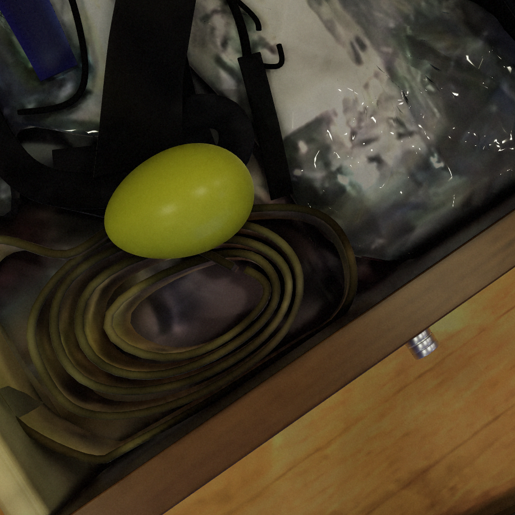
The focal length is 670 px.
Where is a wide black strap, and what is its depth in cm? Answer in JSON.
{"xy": [157, 120], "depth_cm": 26.3}
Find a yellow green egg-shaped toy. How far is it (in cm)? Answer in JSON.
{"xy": [141, 214], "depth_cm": 22.3}
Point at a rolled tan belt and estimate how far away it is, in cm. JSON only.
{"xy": [74, 355], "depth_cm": 25.1}
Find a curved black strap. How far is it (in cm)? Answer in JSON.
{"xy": [56, 194], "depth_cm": 26.2}
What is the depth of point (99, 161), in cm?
25.6
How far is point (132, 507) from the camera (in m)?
0.200
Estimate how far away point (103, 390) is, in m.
0.242
